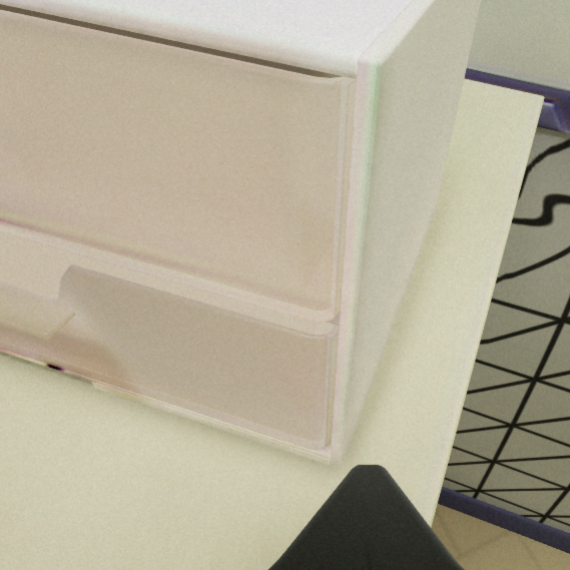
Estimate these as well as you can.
<question>Quick one: depth of the surface at (154,40)?</question>
<answer>11.1 centimetres</answer>
<question>Am I right that the pinkish white drawer box located at (247,218) is closer to the camera than the surface at (352,387), or not? (Y/N)</question>
<answer>Y</answer>
<question>Less than 20 centimetres from the camera: is that where the surface at (354,65) is? (Y/N)</question>
<answer>Y</answer>
<question>How far is the surface at (134,26) from where the picture was taken?</question>
<answer>9.1 centimetres</answer>
<question>Check whether the distance from the camera to the surface at (42,8) exceeds 7 centimetres. (Y/N)</question>
<answer>Y</answer>
